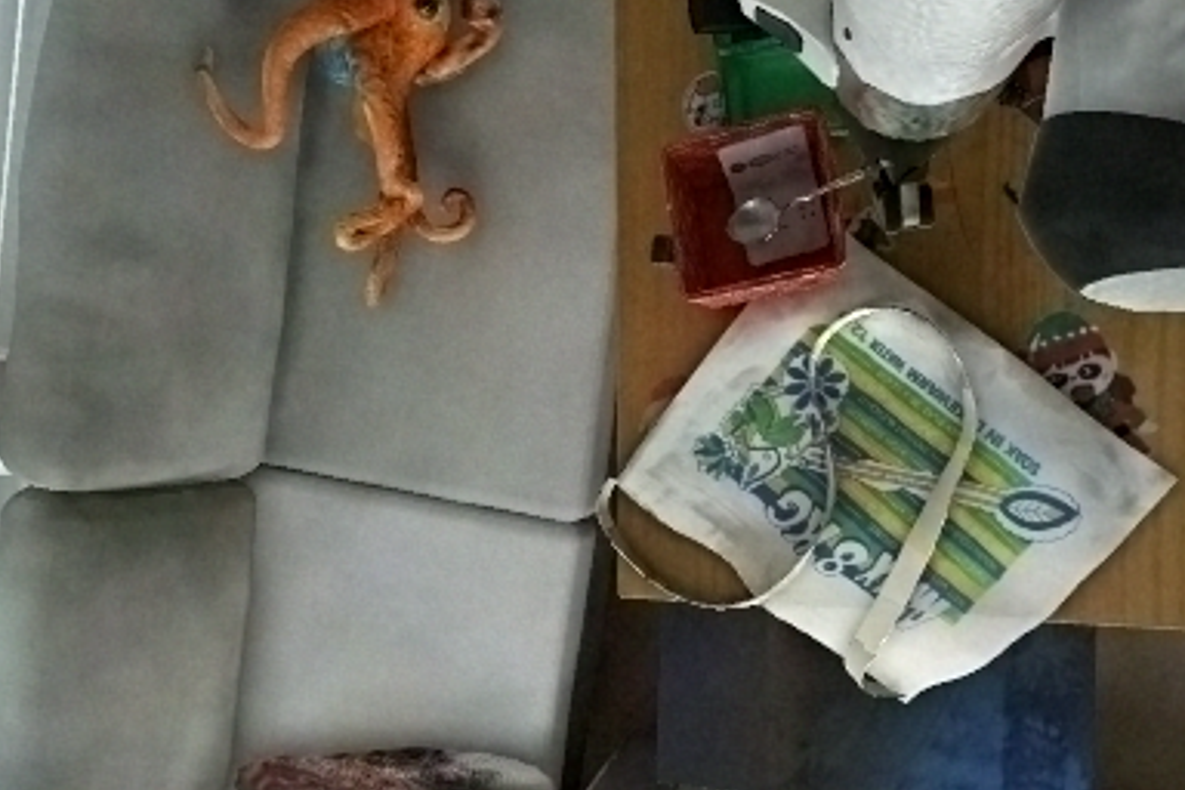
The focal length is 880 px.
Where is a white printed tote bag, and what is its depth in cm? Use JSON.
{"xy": [992, 557], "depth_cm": 72.0}
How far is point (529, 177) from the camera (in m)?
1.38
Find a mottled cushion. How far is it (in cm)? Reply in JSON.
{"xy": [371, 776], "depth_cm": 140.0}
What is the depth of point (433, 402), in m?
1.43
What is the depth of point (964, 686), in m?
1.23
